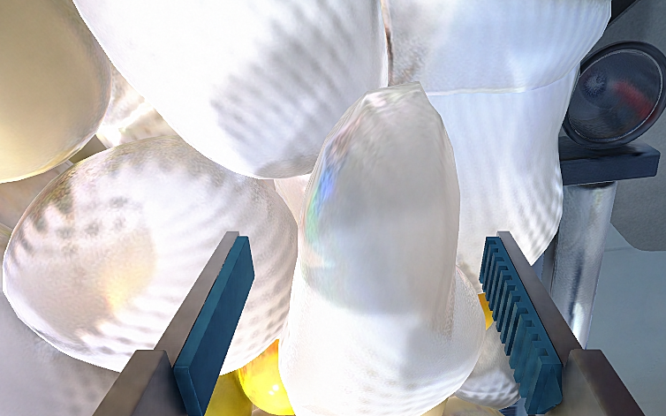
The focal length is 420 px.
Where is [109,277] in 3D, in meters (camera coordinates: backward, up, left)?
(-0.136, -0.022, 0.068)

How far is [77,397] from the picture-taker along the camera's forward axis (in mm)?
156

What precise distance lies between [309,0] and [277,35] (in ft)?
0.041

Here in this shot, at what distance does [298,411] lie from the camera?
6.33 inches

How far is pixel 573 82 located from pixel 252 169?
0.125 metres

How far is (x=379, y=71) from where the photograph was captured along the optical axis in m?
0.142

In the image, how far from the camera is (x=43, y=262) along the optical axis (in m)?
0.138

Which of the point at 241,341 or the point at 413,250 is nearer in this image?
the point at 413,250

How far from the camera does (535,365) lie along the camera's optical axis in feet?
0.280

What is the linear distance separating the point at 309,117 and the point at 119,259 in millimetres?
73

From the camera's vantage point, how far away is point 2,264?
0.154 m

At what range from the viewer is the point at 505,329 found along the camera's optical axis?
0.338ft

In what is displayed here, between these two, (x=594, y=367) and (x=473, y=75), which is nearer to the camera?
(x=594, y=367)

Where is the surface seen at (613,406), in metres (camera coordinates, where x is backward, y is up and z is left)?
(-0.066, -0.033, -0.046)

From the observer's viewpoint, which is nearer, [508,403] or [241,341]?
[241,341]

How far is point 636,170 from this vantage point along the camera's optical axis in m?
0.320

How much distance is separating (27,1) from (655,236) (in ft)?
3.247

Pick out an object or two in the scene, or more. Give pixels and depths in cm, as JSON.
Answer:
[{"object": "white foam net", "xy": [349, 366], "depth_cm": 12.7}, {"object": "dark grey disc", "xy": [608, 71], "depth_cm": 33.8}]
